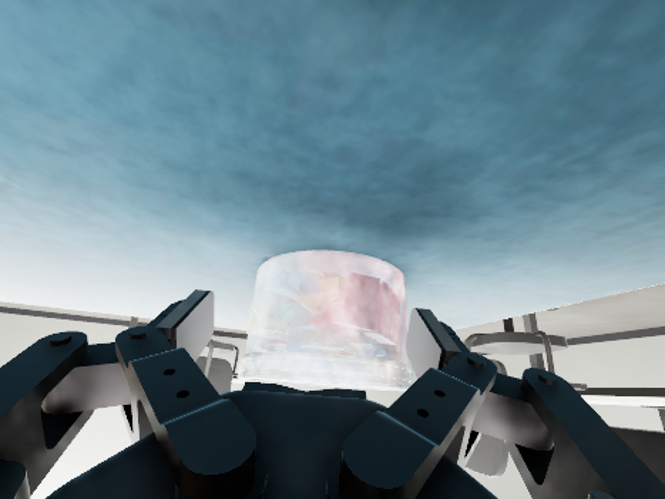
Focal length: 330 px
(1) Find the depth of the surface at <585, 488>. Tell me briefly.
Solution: It's 6.6 centimetres away.
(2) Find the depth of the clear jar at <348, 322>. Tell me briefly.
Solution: It's 16.1 centimetres away.
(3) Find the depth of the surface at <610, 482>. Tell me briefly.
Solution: It's 6.2 centimetres away.
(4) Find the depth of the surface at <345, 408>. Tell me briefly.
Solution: It's 7.6 centimetres away.
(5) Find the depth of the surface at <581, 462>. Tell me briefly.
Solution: It's 6.8 centimetres away.
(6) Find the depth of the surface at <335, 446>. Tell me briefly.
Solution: It's 6.5 centimetres away.
